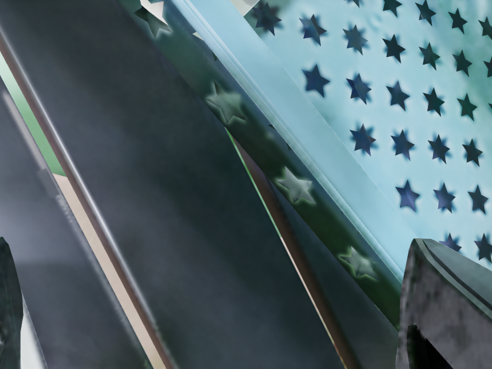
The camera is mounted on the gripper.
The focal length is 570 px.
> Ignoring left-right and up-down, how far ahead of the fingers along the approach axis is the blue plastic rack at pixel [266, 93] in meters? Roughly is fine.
0.05 meters from the fingertips.
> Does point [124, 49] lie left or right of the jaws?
Looks like left.
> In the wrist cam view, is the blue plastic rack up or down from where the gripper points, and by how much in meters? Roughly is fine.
I'd say 0.01 meters up.
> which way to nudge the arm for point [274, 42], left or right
Right!
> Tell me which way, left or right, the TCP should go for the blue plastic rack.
Confirmed: right.
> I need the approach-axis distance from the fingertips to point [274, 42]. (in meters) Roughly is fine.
0.11 meters ahead.
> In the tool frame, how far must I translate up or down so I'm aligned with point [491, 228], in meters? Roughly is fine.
Shift 0.07 meters down.
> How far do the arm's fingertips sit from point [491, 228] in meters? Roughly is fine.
The fingertips are 0.16 meters from point [491, 228].
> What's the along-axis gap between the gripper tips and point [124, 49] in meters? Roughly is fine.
0.13 meters ahead.
